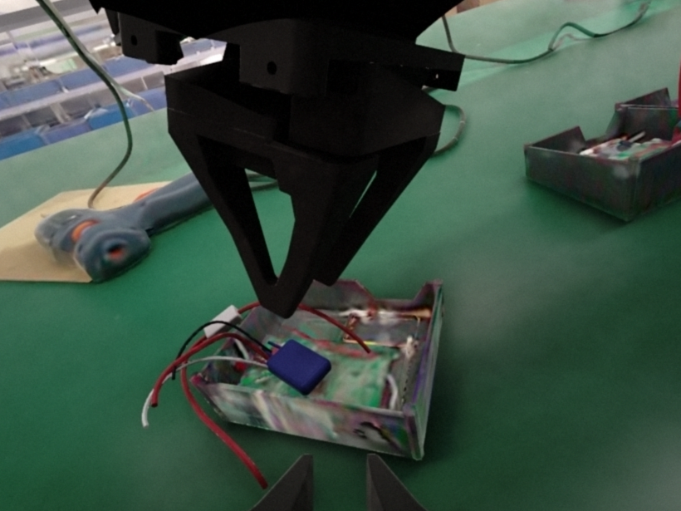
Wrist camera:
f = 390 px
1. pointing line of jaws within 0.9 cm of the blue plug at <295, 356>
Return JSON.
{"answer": false}
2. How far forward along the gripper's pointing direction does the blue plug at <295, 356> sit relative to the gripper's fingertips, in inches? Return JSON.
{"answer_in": 2.7}
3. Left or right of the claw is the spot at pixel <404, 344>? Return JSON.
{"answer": "right"}
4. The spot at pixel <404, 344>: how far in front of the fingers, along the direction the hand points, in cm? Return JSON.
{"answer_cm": 8.2}
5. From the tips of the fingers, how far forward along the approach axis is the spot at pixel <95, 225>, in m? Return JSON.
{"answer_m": 0.214}
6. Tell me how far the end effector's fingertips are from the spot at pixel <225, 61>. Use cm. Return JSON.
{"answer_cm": 13.0}
